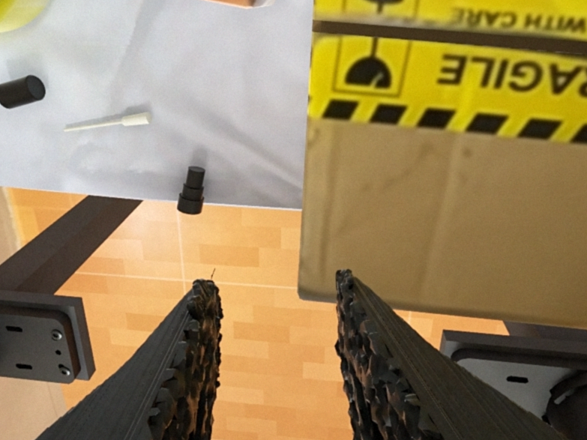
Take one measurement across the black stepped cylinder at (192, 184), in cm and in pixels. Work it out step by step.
Physical size ≈ 3.4 cm
Endpoints: (188, 214), (196, 166)
Apparent size = sqrt((196 - 188)^2 + (214 - 166)^2) = 49 px
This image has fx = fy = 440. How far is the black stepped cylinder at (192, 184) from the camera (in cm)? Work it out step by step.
Distance = focal length * physical size / apparent size = 440 * 3.4 / 49 = 30.5 cm
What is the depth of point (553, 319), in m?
0.18
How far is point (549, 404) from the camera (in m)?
0.31
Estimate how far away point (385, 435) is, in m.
0.06
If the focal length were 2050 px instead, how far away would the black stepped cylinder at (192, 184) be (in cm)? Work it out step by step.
Distance = focal length * physical size / apparent size = 2050 * 3.4 / 49 = 142.2 cm
